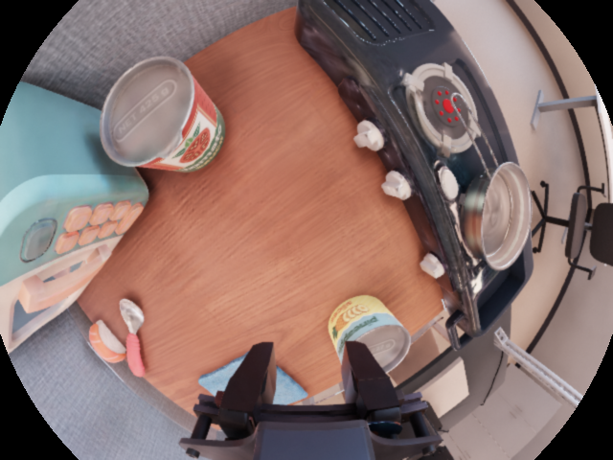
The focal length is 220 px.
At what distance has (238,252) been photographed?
0.188 meters

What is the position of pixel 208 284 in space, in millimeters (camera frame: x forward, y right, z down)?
(190, -91, 50)

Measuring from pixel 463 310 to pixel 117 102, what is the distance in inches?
13.93

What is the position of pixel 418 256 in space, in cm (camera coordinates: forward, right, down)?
(21.5, 11.8, 2.8)

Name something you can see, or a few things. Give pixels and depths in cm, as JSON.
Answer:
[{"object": "salmon", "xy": [107, 352], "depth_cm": 16.1}, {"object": "spoon", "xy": [133, 356], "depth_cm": 17.7}, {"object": "tomato sauce can", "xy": [203, 128], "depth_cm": 11.5}, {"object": "silver metal pan", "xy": [500, 218], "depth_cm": 16.6}]

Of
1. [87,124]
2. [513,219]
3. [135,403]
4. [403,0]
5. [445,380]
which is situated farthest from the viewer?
[445,380]

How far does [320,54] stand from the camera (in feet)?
0.483

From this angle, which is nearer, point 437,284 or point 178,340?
point 178,340

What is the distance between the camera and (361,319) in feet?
0.572

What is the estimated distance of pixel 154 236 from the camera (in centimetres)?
17.4

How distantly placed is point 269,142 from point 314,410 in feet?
0.600

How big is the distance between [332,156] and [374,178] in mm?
43

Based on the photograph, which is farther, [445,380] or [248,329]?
[445,380]

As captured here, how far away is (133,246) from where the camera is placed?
172mm

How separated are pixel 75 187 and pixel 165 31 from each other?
5.54 inches

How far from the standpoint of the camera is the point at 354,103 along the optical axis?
0.517ft

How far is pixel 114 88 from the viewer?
77 mm

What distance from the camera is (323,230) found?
0.640 feet
